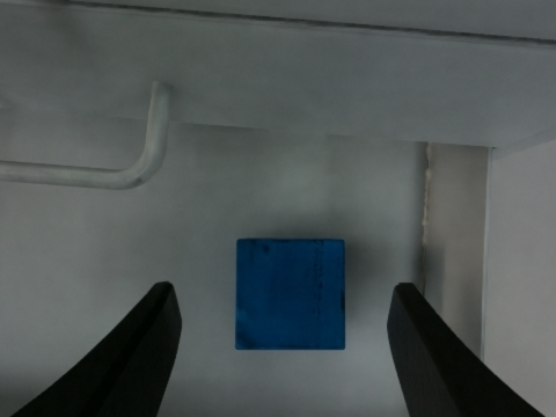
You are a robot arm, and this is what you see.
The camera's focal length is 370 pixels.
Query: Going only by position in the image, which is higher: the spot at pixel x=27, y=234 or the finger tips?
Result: The spot at pixel x=27, y=234
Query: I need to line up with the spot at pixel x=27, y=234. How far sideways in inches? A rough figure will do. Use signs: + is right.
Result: -6
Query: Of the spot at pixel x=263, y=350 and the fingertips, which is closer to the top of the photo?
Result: The fingertips
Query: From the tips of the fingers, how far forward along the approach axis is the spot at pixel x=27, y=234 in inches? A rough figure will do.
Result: 3
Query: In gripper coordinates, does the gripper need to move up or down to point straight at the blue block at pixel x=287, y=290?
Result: down
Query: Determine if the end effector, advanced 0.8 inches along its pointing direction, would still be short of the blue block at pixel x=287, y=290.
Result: Yes
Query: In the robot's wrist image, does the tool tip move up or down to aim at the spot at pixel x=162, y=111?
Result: up
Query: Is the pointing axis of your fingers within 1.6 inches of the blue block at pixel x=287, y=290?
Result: Yes
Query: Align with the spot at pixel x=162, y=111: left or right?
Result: left
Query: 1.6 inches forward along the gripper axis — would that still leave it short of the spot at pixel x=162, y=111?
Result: No
